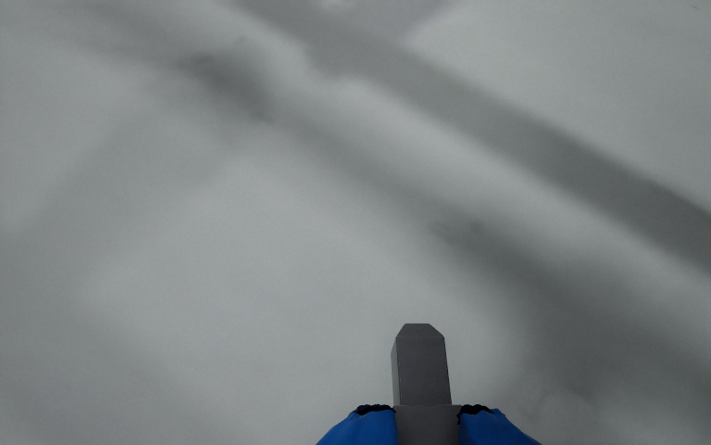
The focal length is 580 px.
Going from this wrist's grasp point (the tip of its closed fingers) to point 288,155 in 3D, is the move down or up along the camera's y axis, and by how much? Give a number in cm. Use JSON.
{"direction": "up", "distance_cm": 5.7}

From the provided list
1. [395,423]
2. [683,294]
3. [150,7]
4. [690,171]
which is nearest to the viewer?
[395,423]

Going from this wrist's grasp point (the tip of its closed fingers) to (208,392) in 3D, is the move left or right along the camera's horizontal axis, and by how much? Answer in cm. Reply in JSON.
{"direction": "left", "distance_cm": 4.0}

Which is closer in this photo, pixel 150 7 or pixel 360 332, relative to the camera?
pixel 360 332

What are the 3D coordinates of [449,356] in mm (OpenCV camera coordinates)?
(26, 37, 160)

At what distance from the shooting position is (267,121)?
7.97 inches

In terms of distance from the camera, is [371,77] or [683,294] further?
[371,77]

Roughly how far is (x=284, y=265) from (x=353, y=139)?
54mm

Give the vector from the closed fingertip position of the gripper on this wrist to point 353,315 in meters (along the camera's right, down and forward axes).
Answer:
(-0.003, -0.008, 0.063)

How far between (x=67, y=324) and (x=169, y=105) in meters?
0.084

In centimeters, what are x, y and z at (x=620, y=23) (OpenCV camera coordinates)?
(11.0, -8.2, 24.1)

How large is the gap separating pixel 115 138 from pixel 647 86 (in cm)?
19.5

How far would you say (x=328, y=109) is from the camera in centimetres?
20.7

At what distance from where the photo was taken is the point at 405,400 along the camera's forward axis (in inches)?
3.92

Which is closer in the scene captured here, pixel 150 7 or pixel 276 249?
pixel 276 249

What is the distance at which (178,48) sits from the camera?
8.65 inches

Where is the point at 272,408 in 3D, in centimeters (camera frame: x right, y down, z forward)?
(-2.1, 4.8, 15.0)

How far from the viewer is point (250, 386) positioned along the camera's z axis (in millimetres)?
153

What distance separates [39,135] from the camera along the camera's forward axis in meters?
0.194

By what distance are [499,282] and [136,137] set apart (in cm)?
12.7

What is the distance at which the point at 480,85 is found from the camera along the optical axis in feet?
0.713

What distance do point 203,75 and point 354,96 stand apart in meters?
0.056

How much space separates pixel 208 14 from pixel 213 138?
2.54 inches

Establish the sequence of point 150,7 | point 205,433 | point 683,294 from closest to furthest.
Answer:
point 205,433 → point 683,294 → point 150,7

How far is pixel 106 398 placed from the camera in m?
0.150

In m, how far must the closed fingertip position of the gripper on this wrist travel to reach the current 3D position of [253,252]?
0.084

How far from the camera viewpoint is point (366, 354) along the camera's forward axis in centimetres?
15.9
